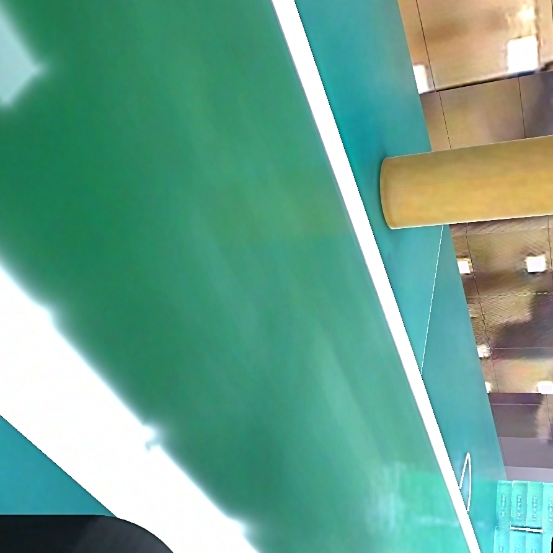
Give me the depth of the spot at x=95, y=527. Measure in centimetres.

3.6 centimetres

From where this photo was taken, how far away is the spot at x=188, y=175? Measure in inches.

17.3 inches

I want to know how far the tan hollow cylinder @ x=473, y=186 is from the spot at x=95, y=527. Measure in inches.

31.5 inches

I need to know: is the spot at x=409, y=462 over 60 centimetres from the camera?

Yes

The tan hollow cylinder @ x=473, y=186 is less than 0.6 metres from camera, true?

No

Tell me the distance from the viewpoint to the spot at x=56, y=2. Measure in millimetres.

339 millimetres

